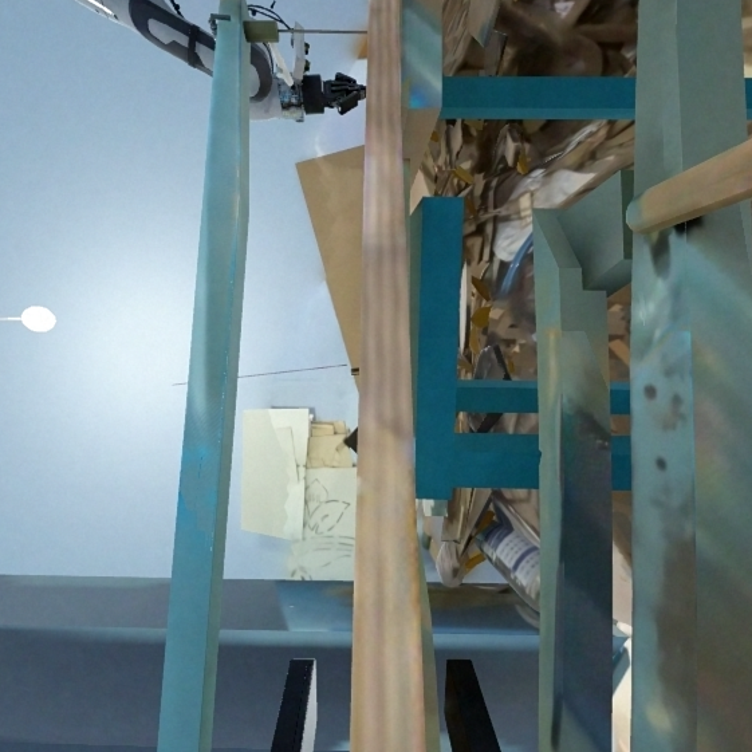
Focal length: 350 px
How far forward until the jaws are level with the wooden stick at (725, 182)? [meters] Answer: 0.095
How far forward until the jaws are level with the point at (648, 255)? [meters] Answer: 0.166
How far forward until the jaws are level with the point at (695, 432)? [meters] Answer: 0.112
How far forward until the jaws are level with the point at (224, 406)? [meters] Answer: 0.330
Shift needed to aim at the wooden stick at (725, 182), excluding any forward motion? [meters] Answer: right: 0.165, up: 0.168
